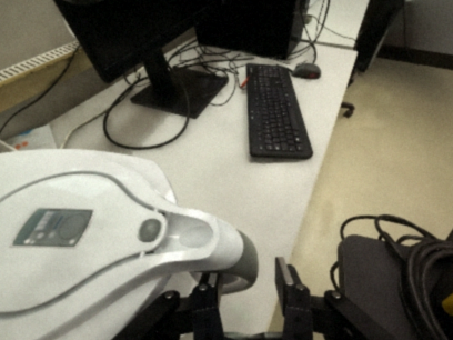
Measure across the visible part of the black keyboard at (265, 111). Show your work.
True span ~ 16.0 cm
Edge pixels: (247, 112), (300, 110)
Apparent span = sqrt((300 - 247)**2 + (112 - 110)**2) = 53 px
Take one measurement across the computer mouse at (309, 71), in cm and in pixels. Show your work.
True span ~ 9.4 cm
Edge pixels: (293, 71), (320, 71)
Apparent span = 320 - 293 = 27 px
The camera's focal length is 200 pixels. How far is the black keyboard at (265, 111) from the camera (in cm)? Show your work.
Depth = focal length * true span / apparent span = 200 * 16.0 / 53 = 60.4 cm
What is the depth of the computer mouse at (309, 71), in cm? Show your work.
Depth = focal length * true span / apparent span = 200 * 9.4 / 27 = 69.6 cm
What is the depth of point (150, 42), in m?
0.440
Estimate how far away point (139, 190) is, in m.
0.137
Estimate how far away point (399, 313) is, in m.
0.217
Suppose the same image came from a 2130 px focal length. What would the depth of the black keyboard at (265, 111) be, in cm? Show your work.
Depth = focal length * true span / apparent span = 2130 * 16.0 / 53 = 643.0 cm
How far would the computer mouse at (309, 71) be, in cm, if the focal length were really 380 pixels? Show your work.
Depth = focal length * true span / apparent span = 380 * 9.4 / 27 = 132.3 cm
